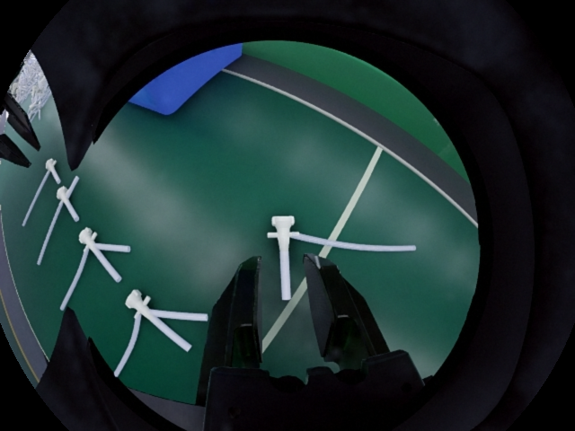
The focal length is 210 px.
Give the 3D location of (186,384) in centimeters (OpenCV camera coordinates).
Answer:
(-6.5, 10.9, 9.4)

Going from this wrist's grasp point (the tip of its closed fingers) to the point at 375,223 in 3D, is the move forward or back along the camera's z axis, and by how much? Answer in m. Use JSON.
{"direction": "forward", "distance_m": 0.030}

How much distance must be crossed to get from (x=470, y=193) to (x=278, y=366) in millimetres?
230

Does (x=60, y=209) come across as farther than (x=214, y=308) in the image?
Yes

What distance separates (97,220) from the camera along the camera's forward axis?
0.399ft

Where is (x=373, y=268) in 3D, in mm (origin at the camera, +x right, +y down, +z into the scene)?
(57, 35, 129)

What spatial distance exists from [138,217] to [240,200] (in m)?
0.078

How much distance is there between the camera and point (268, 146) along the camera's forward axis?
0.152 metres

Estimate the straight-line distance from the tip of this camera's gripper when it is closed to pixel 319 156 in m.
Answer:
0.084

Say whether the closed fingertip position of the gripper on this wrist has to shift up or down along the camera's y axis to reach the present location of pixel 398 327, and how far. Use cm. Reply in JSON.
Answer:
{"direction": "down", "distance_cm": 5.3}

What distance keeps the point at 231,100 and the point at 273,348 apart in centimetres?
19.7

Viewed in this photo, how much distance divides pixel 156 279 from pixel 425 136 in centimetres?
27.2

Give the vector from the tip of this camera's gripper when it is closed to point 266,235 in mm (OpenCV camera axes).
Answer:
(-11, -11, 22)

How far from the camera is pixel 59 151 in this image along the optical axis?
0.455 feet

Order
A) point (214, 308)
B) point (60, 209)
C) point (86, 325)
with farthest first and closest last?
point (60, 209) > point (86, 325) > point (214, 308)

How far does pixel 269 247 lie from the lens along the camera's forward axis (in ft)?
0.421

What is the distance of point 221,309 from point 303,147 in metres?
0.127

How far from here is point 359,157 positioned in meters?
0.156

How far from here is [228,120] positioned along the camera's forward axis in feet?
0.518

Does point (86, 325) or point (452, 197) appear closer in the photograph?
point (86, 325)

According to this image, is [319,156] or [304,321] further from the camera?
[319,156]

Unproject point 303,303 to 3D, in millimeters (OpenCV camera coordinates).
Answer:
(9, 52, 119)

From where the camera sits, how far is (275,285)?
121mm

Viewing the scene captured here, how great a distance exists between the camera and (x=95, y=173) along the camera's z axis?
0.134 m

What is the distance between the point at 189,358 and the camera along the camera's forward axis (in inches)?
3.96

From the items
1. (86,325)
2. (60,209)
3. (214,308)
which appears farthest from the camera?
(60,209)

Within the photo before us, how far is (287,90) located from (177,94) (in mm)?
101
